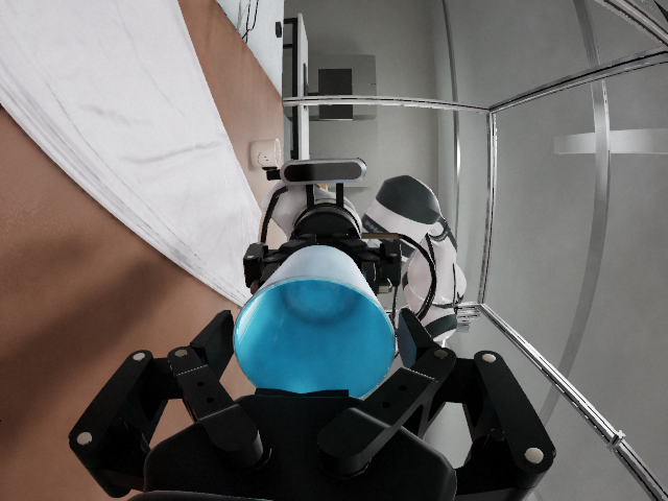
The cup @ (342, 332) has a depth from the camera of 0.190 m.
The cup @ (342, 332) and the surface at (431, 370) are 0.101 m apart.
Taking depth into account, the surface at (269, 113) and the white mug @ (260, 154) are 0.379 m apart.
By my estimate, the white mug @ (260, 154) is 0.859 m from the camera.
